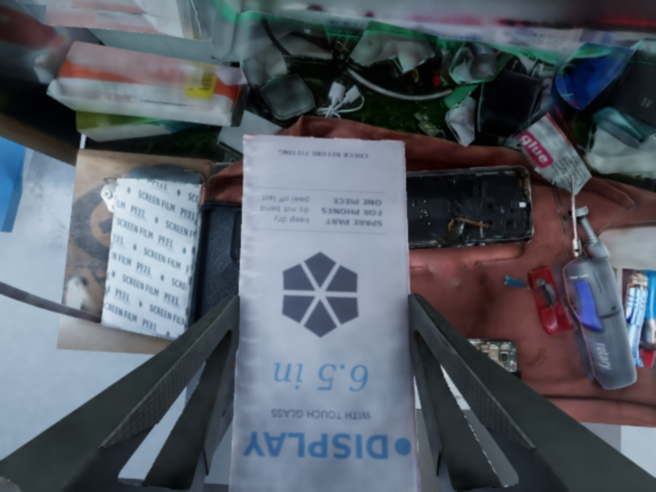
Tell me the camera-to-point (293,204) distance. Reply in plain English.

The camera sees point (293,204) at a depth of 10.2cm.

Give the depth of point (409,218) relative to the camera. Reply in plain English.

In camera coordinates, point (409,218) has a depth of 23.2cm.

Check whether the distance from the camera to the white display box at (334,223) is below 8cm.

nope

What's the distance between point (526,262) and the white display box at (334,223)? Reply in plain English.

Point (526,262) and the white display box at (334,223) are 26.1cm apart.

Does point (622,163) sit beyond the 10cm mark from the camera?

yep

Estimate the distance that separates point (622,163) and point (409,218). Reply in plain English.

From point (622,163) to point (409,218) it is 25.3cm.

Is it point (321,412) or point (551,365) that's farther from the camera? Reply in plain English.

Depth comparison of point (321,412) and point (551,365): the farther is point (551,365).

